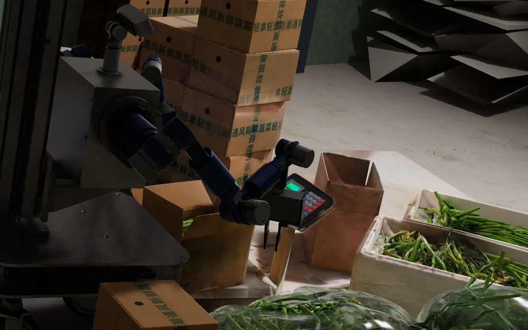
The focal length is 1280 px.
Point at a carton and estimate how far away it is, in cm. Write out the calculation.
Location: (234, 76)
Endpoints: (190, 68), (293, 81)
Apparent size = √((293 − 190)² + (81 − 68)²) = 104 px
Actual size ≈ 36.1 cm
Distance from the camera = focal length × actual size / apparent size = 1280 × 36.1 / 104 = 444.3 cm
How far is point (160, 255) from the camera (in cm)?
332.7
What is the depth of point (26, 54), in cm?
315.7
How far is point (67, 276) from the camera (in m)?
3.182
